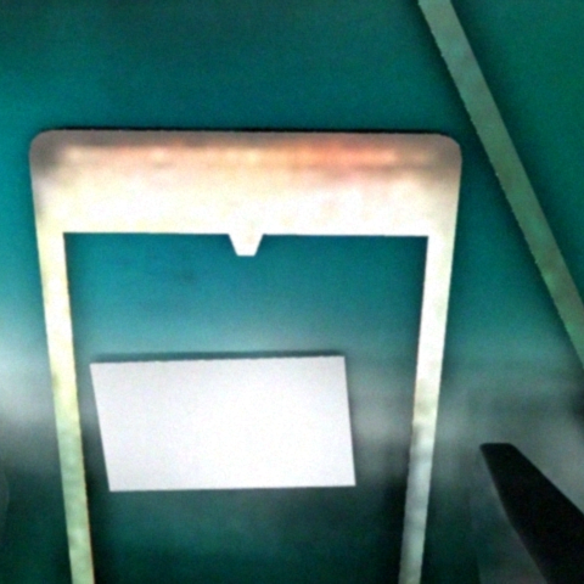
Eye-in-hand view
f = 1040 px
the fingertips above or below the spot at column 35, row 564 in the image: above
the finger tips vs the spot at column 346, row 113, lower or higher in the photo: lower
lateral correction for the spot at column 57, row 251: left
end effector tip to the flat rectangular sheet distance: 10 millimetres
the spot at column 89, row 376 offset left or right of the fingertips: left 20 millimetres
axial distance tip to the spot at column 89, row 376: 12 millimetres
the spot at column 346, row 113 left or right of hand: right
